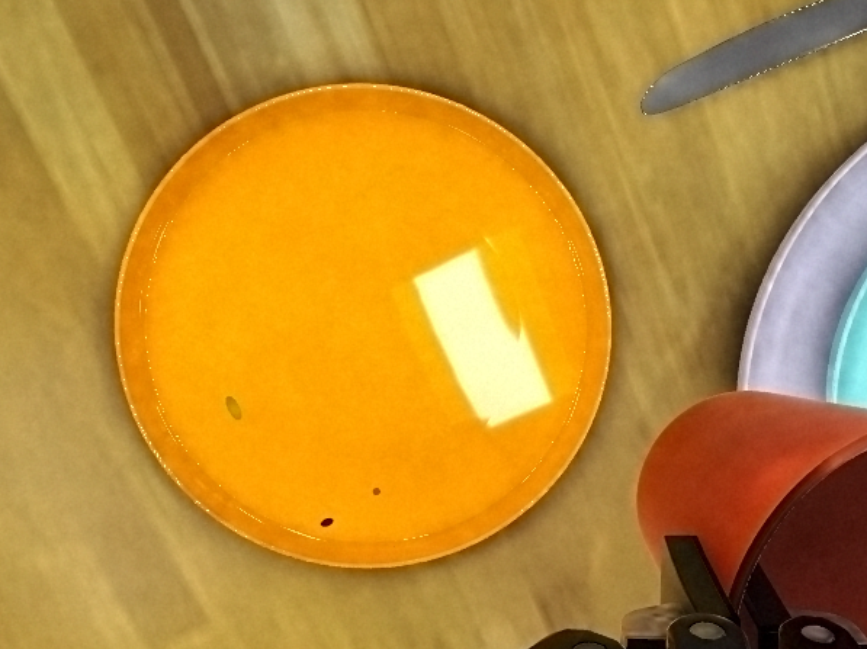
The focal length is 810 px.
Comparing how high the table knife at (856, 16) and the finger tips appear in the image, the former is higher.
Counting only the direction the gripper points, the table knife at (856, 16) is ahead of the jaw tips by 18 centimetres.
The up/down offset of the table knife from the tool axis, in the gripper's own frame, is 15 centimetres up.
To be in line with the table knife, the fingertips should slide 9 centimetres to the right.
